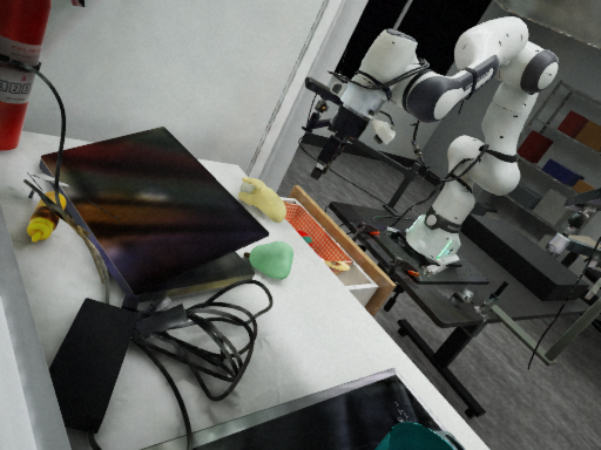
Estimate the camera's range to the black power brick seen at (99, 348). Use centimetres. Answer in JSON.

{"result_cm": 51.4}

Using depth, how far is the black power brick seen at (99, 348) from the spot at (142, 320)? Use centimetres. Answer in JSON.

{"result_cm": 6.5}

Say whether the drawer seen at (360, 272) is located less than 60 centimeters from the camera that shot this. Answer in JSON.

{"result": false}

